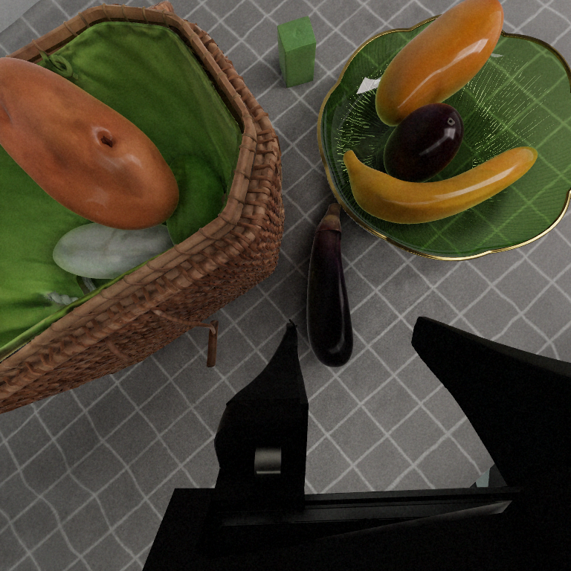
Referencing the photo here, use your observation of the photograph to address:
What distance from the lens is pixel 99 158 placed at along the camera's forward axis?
0.319ft

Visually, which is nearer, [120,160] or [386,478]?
[120,160]

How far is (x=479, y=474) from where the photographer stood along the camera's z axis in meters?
0.18

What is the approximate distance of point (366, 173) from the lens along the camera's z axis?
0.18 metres

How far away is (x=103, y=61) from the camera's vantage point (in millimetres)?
113

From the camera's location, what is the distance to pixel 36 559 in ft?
0.66

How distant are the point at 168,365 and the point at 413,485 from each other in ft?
0.94

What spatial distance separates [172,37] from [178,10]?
0.935 feet

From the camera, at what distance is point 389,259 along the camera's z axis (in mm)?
206

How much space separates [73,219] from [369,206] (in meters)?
0.29

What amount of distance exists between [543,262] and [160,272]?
0.36 meters

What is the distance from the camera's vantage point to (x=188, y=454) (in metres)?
0.20

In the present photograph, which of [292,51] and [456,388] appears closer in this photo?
[456,388]

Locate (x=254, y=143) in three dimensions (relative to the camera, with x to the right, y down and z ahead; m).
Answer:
(-0.016, -0.074, 0.096)

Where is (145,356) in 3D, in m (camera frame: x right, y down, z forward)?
(-0.146, 0.074, 0.191)

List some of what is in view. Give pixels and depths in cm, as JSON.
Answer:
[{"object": "green block", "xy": [301, 53], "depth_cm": 20.0}, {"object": "yellow banana", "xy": [493, 178], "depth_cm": 16.6}, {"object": "orange yellow mango", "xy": [463, 47], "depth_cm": 15.5}, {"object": "brown potato", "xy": [47, 130], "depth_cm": 8.9}, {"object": "purple eggplant", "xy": [336, 317], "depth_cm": 16.0}, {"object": "dark purple plum", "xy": [413, 143], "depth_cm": 16.2}]

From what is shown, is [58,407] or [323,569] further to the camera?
[58,407]

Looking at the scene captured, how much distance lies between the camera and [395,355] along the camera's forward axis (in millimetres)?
197
